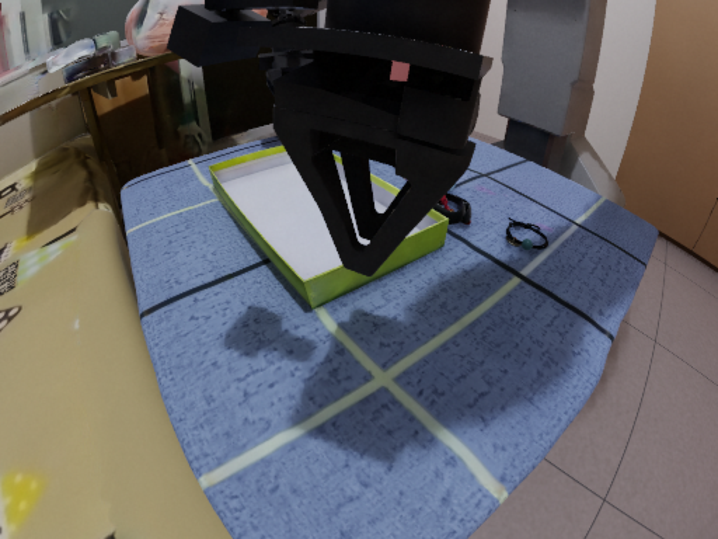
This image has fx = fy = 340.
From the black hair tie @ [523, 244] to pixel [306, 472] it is 11.6 inches.
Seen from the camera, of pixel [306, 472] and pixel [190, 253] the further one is pixel [190, 253].
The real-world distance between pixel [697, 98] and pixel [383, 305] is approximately 69.5 inches.
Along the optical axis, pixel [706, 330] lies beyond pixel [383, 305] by 21.0 inches.
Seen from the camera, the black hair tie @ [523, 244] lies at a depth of 13.1 inches.
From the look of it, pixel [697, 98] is 33.1 inches from the camera.
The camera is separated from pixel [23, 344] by 11.2 inches.
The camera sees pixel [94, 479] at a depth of 7.4 inches.
